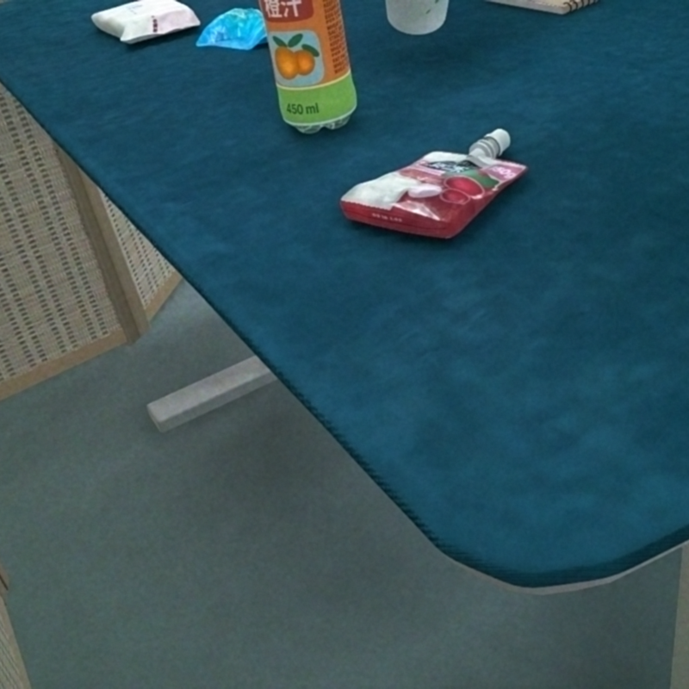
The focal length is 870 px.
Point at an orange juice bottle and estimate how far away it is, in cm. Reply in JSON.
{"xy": [303, 45], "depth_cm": 66.6}
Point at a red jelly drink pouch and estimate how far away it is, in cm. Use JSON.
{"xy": [417, 188], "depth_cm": 54.1}
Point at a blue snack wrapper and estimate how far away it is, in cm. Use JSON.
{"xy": [222, 34], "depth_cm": 99.1}
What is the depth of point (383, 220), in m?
0.544
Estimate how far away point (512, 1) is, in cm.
93.3
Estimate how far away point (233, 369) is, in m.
1.711
